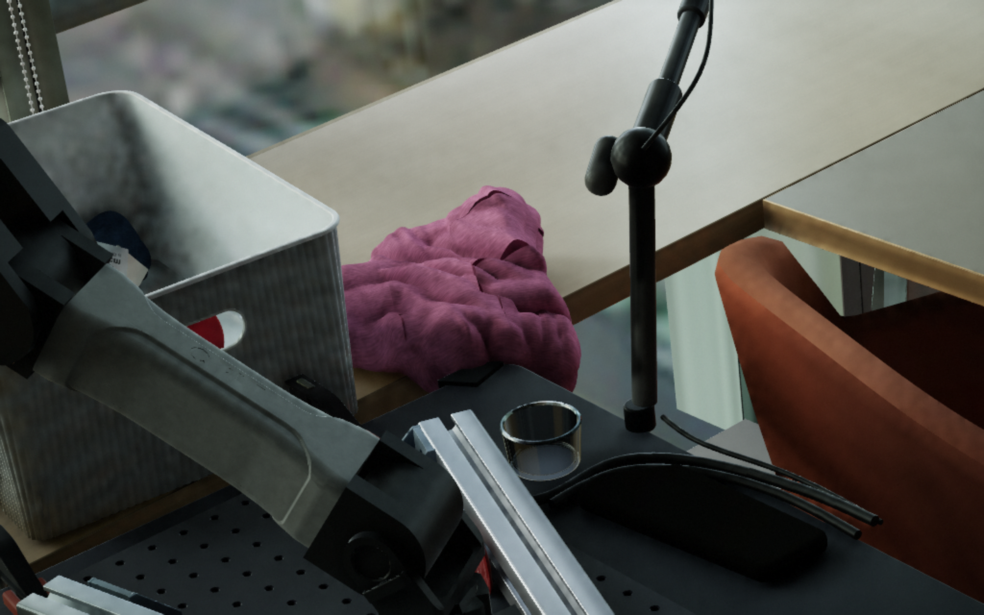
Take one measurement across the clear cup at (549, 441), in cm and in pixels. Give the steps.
Real span ≈ 5.4 cm
Opposite edges: (503, 441), (581, 441)
Span in the image = 581 - 503 = 78 px
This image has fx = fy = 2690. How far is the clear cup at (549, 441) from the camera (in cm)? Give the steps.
Depth = focal length × real span / span in the image = 2690 × 5.4 / 78 = 186.2 cm
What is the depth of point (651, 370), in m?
1.88
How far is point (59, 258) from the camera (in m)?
1.58
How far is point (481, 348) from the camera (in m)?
2.01
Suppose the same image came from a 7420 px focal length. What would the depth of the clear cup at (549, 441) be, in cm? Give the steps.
Depth = focal length × real span / span in the image = 7420 × 5.4 / 78 = 513.7 cm
